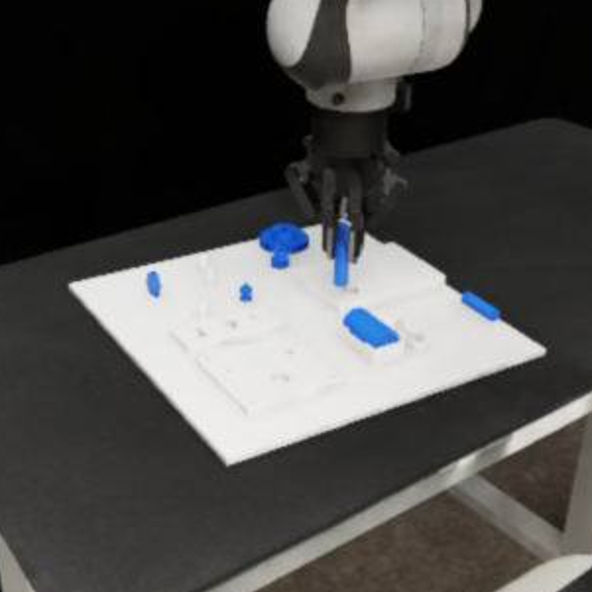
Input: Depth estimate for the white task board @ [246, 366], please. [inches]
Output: 40.4
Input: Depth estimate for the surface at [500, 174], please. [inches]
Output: 60.9
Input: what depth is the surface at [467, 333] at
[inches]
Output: 43.8
